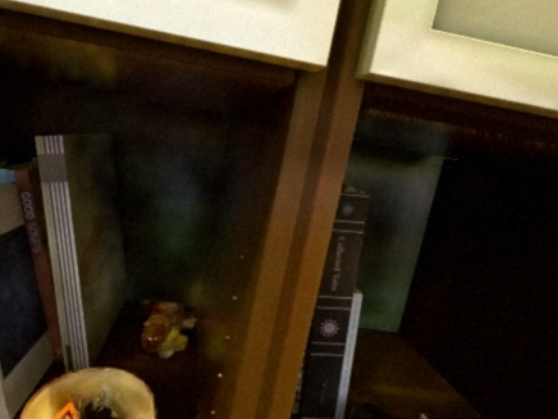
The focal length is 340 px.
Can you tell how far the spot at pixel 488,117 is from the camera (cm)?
23.1 centimetres.
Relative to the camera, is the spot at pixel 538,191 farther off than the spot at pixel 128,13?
Yes.
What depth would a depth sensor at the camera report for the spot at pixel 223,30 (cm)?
16.2 centimetres.
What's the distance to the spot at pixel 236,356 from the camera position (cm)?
24.8 centimetres.
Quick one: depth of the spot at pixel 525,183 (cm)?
50.2 centimetres.
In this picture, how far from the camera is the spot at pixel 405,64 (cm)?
19.1 centimetres.
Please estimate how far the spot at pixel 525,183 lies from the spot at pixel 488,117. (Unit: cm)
32.7 centimetres.
